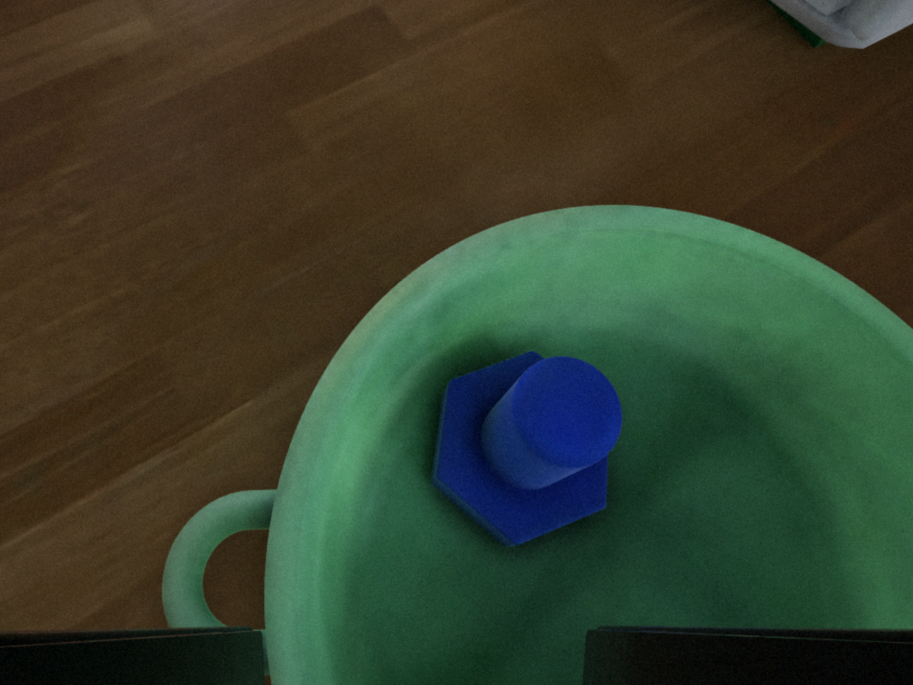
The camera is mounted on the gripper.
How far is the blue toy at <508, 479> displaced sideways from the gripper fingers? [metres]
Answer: My estimate is 0.024 metres to the right.
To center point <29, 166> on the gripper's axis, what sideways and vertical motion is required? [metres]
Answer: Shift 0.122 metres to the left and 0.040 metres up.
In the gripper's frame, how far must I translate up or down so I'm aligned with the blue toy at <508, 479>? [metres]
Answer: It's 0.025 metres down.
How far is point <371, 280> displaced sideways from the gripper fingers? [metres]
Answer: My estimate is 0.011 metres to the left.
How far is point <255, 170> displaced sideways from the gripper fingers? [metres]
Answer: My estimate is 0.049 metres to the left.
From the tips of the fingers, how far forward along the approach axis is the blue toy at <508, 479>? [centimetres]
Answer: Still 8.0 centimetres.
